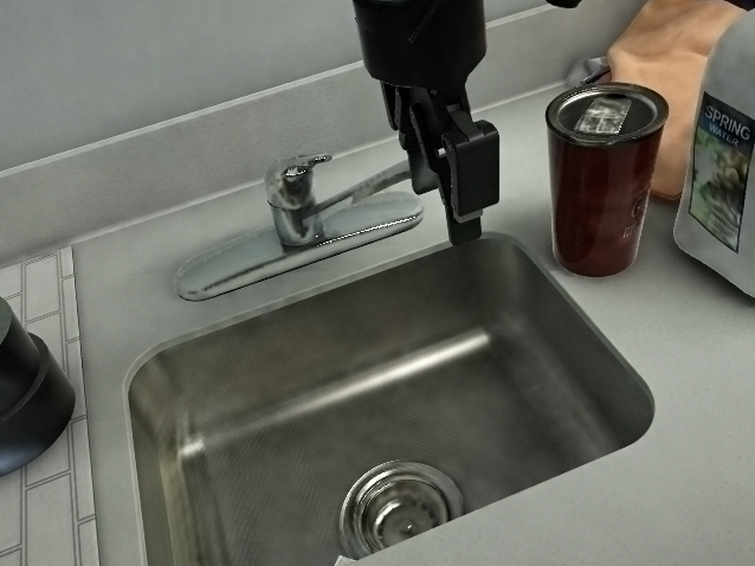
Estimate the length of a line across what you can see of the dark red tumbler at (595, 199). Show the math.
True size ≈ 7.7 cm
Opposite edges: (550, 200), (648, 199)
Apparent size = sqrt((648 - 550)^2 + (200 - 199)^2) = 98 px
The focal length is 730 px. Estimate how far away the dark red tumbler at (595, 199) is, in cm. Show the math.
Distance = focal length * true size / apparent size = 730 * 7.7 / 98 = 57.4 cm
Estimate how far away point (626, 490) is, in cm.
48.0
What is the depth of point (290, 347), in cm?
72.2
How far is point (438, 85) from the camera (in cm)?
41.1
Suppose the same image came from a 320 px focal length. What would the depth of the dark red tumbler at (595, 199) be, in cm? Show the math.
Distance = focal length * true size / apparent size = 320 * 7.7 / 98 = 25.1 cm
